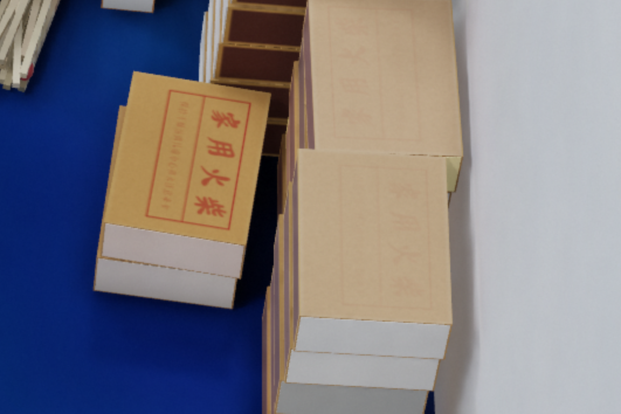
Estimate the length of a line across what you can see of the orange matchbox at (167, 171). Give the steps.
Real size: about 3.6 cm
Opposite edges: (115, 163), (256, 186)
Size in pixels = sqrt((256 - 115)^2 + (186 - 163)^2) = 143 px
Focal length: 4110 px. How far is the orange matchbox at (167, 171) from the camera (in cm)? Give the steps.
Depth = focal length * real size / size in pixels = 4110 * 3.6 / 143 = 103.5 cm
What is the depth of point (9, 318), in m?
1.036
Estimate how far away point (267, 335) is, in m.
1.021
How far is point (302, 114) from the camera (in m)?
1.019
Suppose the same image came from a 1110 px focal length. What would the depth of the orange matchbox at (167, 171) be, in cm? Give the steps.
Depth = focal length * real size / size in pixels = 1110 * 3.6 / 143 = 27.9 cm
